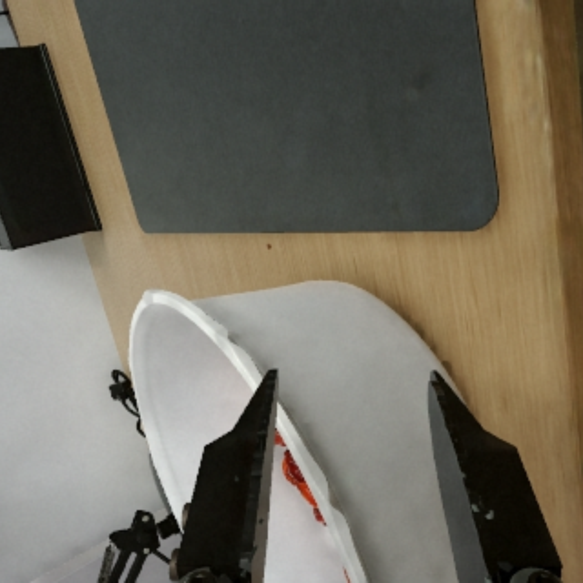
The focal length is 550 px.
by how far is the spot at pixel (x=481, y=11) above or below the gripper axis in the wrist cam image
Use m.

up: 0.080

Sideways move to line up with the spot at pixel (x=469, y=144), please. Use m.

right: 0.046

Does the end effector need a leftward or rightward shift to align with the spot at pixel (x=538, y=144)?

right

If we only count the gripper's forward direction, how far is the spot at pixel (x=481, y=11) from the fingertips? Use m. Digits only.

0.091

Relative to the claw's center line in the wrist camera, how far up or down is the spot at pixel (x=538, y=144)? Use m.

up: 0.042

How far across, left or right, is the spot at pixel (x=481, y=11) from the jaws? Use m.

right: 0.045

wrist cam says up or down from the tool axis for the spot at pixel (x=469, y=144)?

up

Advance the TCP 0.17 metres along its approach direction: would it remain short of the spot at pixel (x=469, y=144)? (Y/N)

N.

